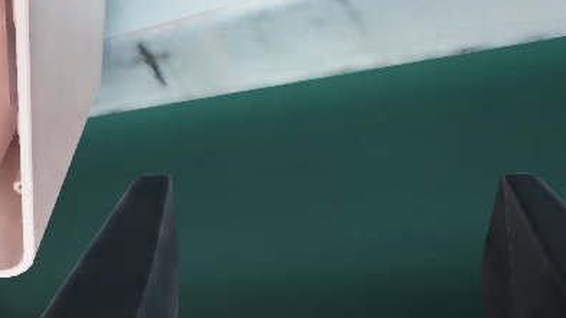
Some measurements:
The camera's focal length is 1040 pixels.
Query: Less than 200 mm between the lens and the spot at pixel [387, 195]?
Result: No.
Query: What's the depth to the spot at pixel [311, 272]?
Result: The camera is 36.7 cm from the spot at pixel [311, 272].
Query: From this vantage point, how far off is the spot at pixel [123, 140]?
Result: The depth is 32.9 cm.
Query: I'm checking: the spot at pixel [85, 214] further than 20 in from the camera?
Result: No.
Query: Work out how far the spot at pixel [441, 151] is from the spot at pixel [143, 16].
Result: About 10.2 cm, straight-line.
